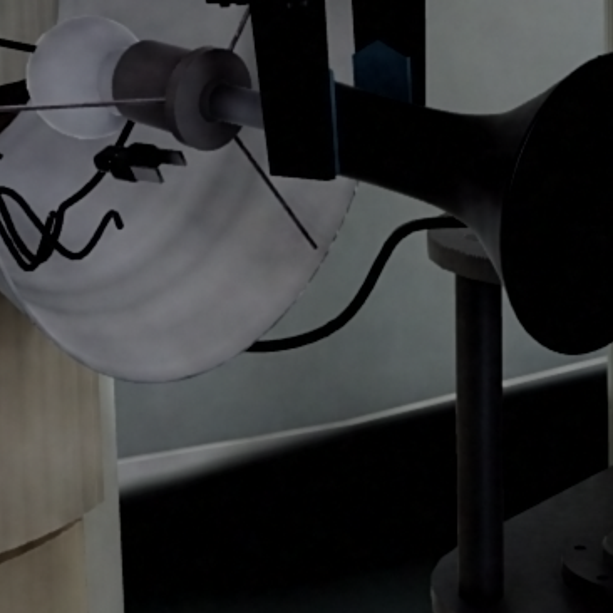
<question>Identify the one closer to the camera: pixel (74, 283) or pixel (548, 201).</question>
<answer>pixel (548, 201)</answer>
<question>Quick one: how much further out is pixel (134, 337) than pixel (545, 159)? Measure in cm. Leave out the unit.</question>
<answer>21.1</answer>
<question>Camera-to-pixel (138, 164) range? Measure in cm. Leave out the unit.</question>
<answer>83.8</answer>
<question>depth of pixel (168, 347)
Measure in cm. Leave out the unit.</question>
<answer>90.1</answer>
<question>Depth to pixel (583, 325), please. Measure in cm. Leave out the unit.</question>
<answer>72.7</answer>
